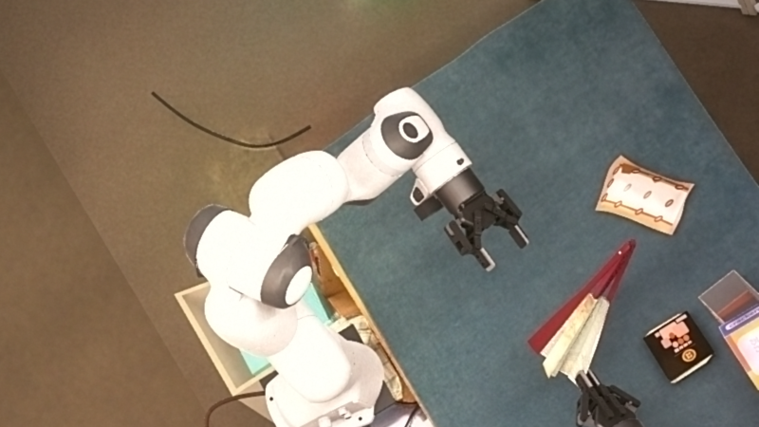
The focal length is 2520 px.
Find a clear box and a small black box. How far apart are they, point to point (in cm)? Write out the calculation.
Clear box: at (722, 299), depth ≈ 426.5 cm
Small black box: at (672, 351), depth ≈ 436.5 cm
Difference in the image plane ≈ 11.3 cm
Depth difference = 436.5 - 426.5 = 10.0 cm
Distance = √(difference in the image plane² + depth difference²) = √(11.3² + 10.0²) = 15.1 cm
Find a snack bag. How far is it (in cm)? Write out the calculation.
Pixel: (653, 202)
Opposite edges: (605, 181), (682, 212)
Size in pixels = √((682 - 605)² + (212 - 181)²) = 83 px
Actual size ≈ 14.9 cm
Depth = focal length × actual size / size in pixels = 2520 × 14.9 / 83 = 452.4 cm
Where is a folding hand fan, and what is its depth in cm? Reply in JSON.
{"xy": [562, 348], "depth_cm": 420.1}
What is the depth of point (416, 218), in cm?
460.0
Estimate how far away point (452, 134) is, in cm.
461.8
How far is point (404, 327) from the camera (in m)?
4.557
